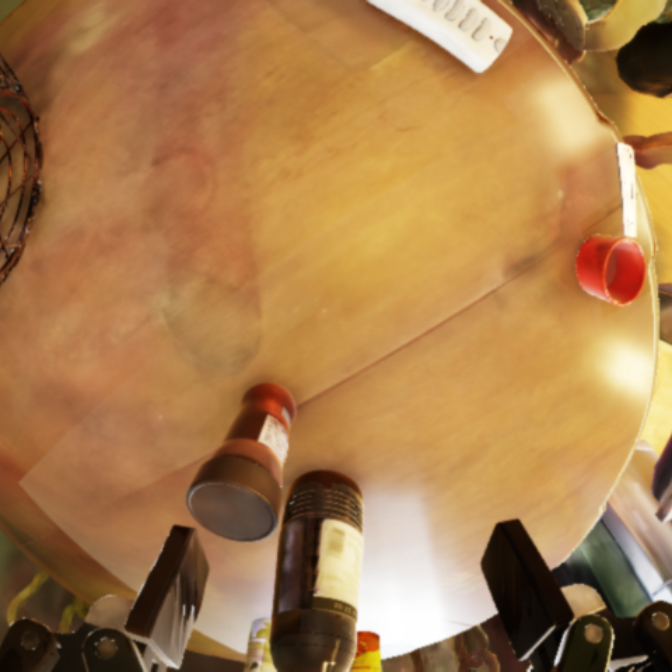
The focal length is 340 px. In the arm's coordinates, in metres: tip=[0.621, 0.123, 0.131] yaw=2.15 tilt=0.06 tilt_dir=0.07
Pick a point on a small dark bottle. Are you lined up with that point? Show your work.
Small dark bottle: at (259, 423)
Spot straight below the gripper: (344, 344)
Offset right in the picture ≈ -0.052 m
Offset up in the picture ≈ -0.030 m
Picture right, in the arm's axes = (cos(yaw), sin(yaw)) = (cos(2.15), sin(2.15)) = (-0.547, 0.837)
Picture up, in the arm's axes = (-sin(yaw), cos(yaw)) = (-0.837, -0.547)
Move = offset right × picture right + offset up × picture up = -0.052 × (-0.547, 0.837) + (-0.030) × (-0.837, -0.547) = (0.054, -0.027) m
New position = tip + move = (0.621, 0.123) + (0.054, -0.027) = (0.675, 0.096) m
Length of the move = √(0.054² + (-0.027)²) = 0.060 m
Lined up (within 0.02 m)? 0.060 ≥ 0.02, so no
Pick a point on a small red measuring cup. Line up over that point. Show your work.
Small red measuring cup: at (611, 277)
Spot straight below the gripper: (344, 344)
Offset right in the picture ≈ 0.222 m
Offset up in the picture ≈ 0.060 m
Picture right, in the arm's axes = (cos(yaw), sin(yaw)) = (cos(2.15), sin(2.15)) = (-0.547, 0.837)
Picture up, in the arm's axes = (-sin(yaw), cos(yaw)) = (-0.837, -0.547)
Move = offset right × picture right + offset up × picture up = 0.222 × (-0.547, 0.837) + 0.060 × (-0.837, -0.547) = (-0.172, 0.153) m
New position = tip + move = (0.621, 0.123) + (-0.172, 0.153) = (0.449, 0.276) m
Length of the move = √((-0.172)² + 0.153²) = 0.230 m
Lined up already (within 0.02 m)? 0.230 ≥ 0.02, so no
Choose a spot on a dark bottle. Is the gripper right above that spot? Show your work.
Dark bottle: at (301, 604)
Spot straight below the gripper: (344, 344)
Offset right in the picture ≈ -0.025 m
Offset up in the picture ≈ -0.119 m
Picture right, in the arm's axes = (cos(yaw), sin(yaw)) = (cos(2.15), sin(2.15)) = (-0.547, 0.837)
Picture up, in the arm's axes = (-sin(yaw), cos(yaw)) = (-0.837, -0.547)
Move = offset right × picture right + offset up × picture up = -0.025 × (-0.547, 0.837) + (-0.119) × (-0.837, -0.547) = (0.113, 0.044) m
New position = tip + move = (0.621, 0.123) + (0.113, 0.044) = (0.734, 0.167) m
Length of the move = √(0.113² + 0.044²) = 0.121 m
Lined up (within 0.02 m)? 0.121 ≥ 0.02, so no
